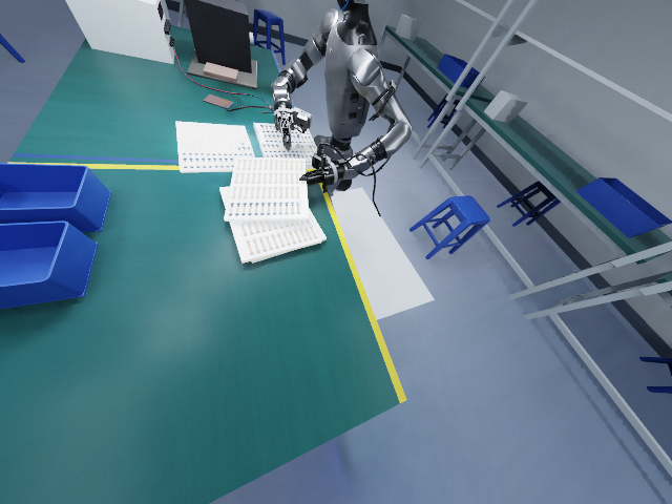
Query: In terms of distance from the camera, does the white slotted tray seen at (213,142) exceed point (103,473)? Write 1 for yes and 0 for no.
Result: 1
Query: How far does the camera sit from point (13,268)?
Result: 14.2 in
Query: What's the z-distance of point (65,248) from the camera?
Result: 13.6 in
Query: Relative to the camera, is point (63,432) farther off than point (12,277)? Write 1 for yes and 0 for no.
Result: 0
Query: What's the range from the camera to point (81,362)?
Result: 12.9 in
